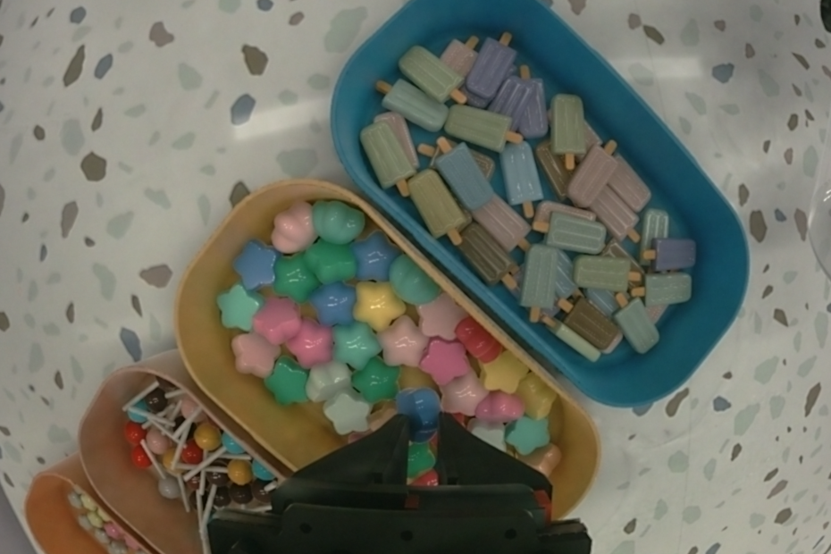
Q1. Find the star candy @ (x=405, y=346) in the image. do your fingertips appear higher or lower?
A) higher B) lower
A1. B)

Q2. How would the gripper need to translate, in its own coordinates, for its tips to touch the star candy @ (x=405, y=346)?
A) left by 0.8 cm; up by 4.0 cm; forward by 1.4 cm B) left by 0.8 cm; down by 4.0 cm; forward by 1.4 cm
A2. A)

